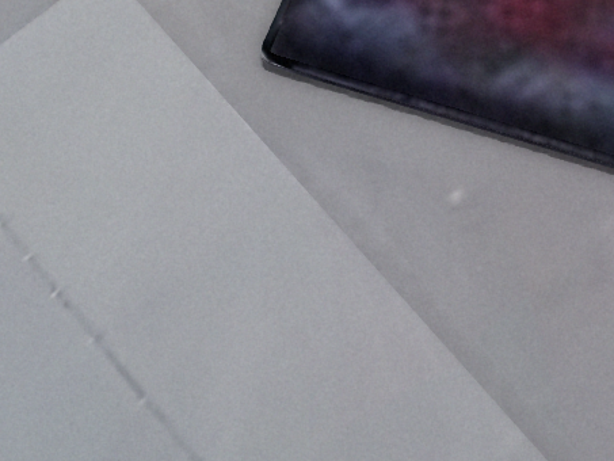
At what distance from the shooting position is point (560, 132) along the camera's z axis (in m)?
0.804

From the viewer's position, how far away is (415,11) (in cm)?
83.0

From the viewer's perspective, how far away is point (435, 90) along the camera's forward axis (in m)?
0.815

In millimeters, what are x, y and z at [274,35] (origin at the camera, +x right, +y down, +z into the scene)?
(-17, -103, 828)

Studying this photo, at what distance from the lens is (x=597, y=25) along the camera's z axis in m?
0.822

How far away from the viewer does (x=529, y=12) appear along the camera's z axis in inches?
32.53

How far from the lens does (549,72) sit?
81.5cm

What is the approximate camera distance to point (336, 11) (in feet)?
2.733

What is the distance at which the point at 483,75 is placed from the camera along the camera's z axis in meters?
0.816

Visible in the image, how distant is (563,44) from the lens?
2.688 ft
